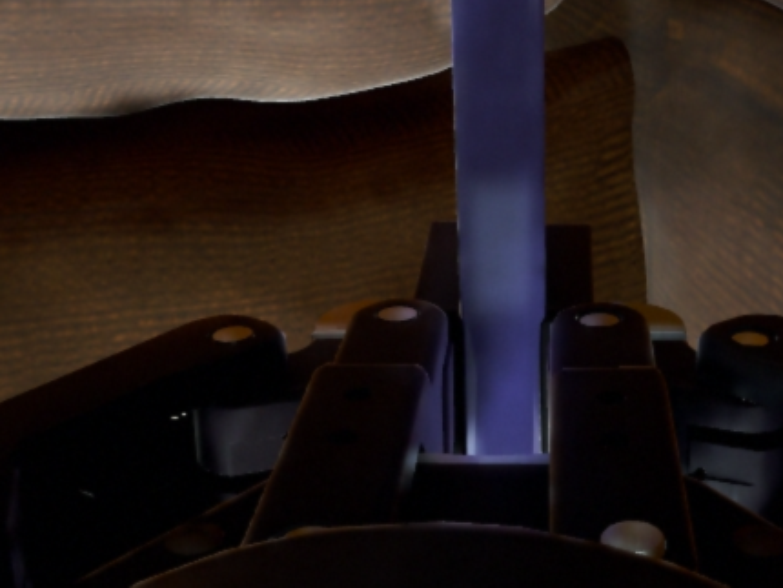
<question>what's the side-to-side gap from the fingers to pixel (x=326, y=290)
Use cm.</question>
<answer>5.6 to the left</answer>
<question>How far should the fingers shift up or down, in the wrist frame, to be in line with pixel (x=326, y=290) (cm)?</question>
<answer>6.5 down</answer>
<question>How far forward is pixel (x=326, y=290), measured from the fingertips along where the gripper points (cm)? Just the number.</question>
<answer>16.0</answer>
